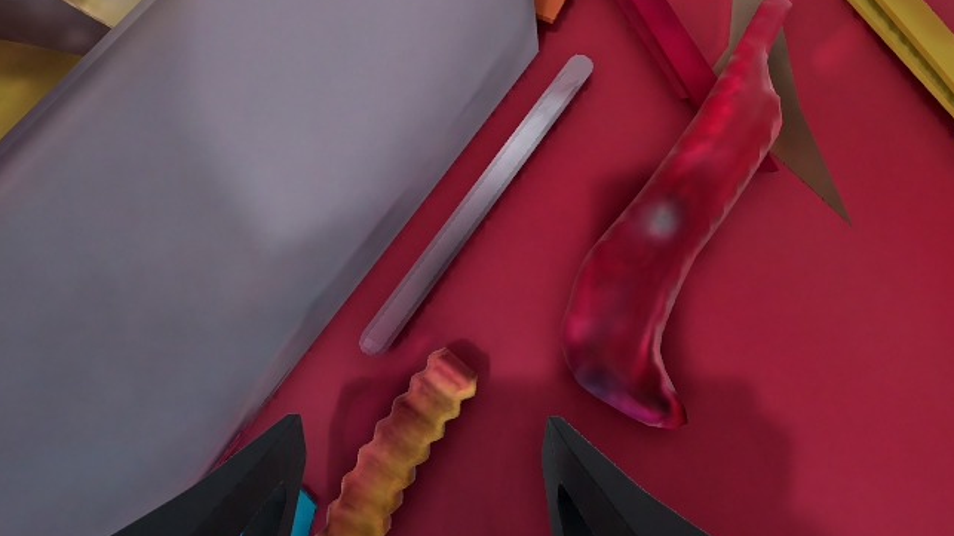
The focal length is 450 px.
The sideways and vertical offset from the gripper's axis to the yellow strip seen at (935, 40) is 16 cm right and 9 cm up.
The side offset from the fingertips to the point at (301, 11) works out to 2 cm left.
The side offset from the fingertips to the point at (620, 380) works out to 5 cm right.
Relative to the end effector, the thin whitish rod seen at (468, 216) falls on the right.
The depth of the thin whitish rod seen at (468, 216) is 13 cm.
